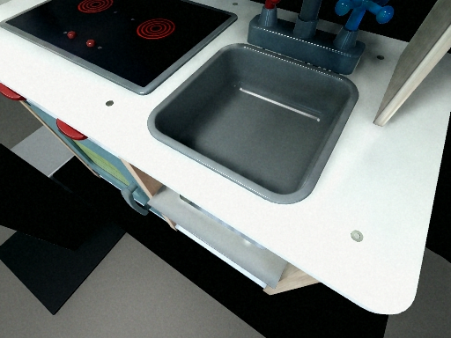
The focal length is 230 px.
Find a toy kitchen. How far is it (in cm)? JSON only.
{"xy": [401, 117], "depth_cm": 21.1}
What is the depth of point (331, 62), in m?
0.243
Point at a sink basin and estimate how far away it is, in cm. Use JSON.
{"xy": [267, 113], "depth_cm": 29.4}
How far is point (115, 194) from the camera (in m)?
0.594
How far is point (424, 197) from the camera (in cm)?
16.9
